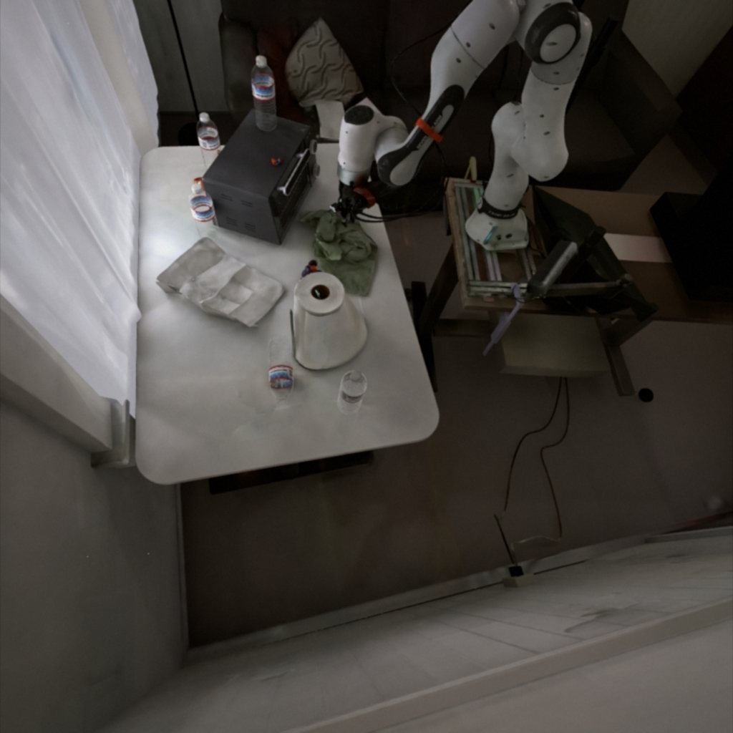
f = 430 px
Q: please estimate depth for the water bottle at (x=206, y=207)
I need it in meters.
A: 1.24
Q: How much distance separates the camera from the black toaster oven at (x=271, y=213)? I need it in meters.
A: 1.25
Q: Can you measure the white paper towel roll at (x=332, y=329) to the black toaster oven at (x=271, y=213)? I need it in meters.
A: 0.46
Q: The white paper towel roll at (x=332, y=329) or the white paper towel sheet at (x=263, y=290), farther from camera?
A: white paper towel sheet
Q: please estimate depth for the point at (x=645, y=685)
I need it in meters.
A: 0.46
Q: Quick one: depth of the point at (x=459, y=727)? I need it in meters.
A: 0.47
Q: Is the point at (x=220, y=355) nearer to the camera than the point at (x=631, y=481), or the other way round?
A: point at (x=220, y=355)
